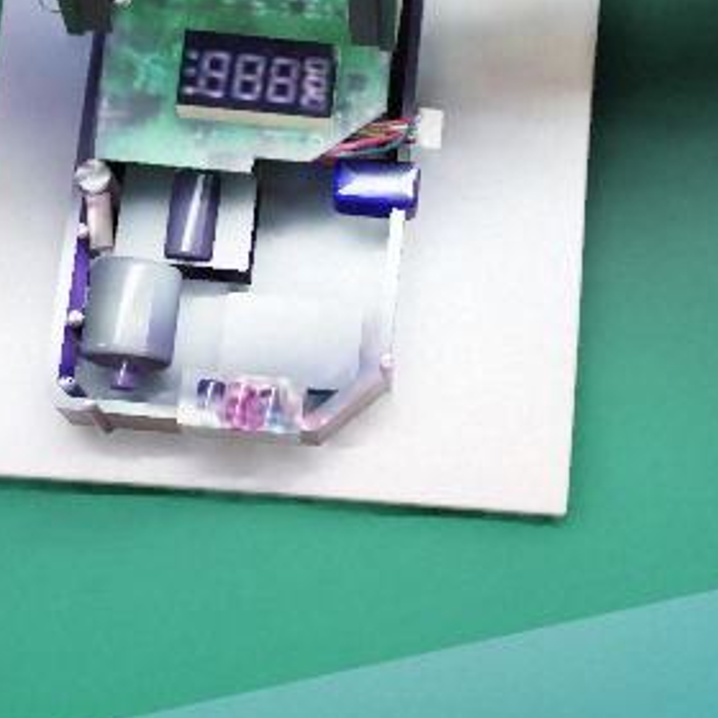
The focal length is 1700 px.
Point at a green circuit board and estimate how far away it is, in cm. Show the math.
Location: (206, 24)
Opposite edges: (105, 50), (389, 77)
Apparent size = sqrt((389 - 105)**2 + (77 - 50)**2) = 285 px
Actual size ~ 8.4 cm
Depth = focal length * actual size / apparent size = 1700 * 8.4 / 285 = 50.1 cm
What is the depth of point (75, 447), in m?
0.52
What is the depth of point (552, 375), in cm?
53.8
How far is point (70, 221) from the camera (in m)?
0.51
